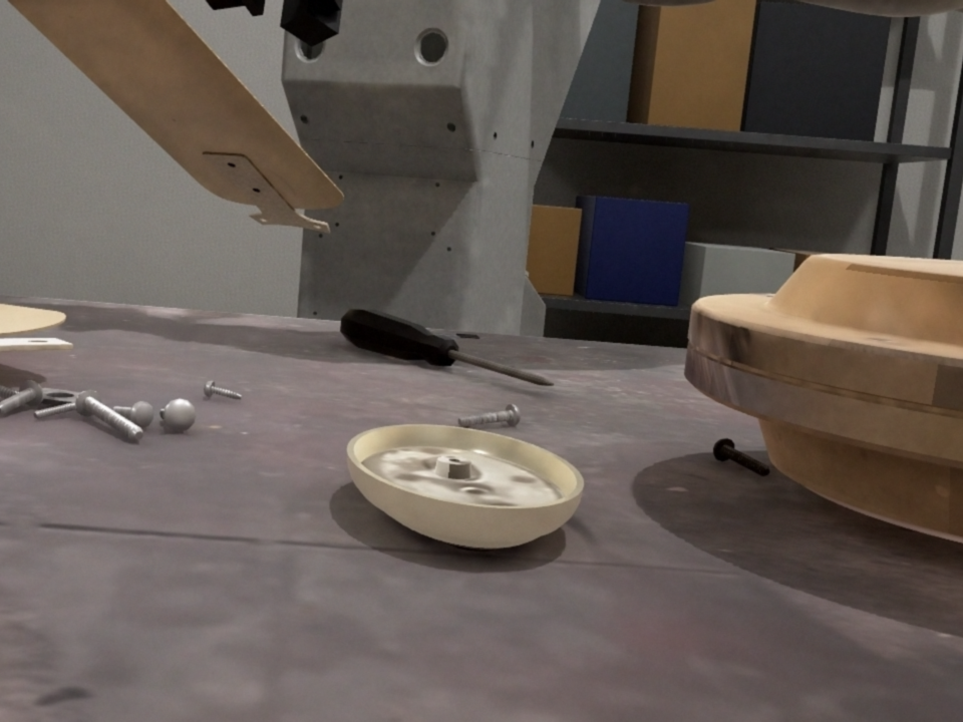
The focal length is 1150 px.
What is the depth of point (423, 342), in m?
0.556
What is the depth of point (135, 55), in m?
0.721
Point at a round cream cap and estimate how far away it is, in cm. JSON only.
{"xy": [396, 464], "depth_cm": 31.5}
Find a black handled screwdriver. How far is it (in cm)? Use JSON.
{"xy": [355, 328], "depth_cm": 59.4}
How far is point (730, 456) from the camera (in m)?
0.391
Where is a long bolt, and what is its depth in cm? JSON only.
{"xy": [92, 401], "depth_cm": 37.9}
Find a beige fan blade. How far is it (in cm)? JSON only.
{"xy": [222, 132], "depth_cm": 80.1}
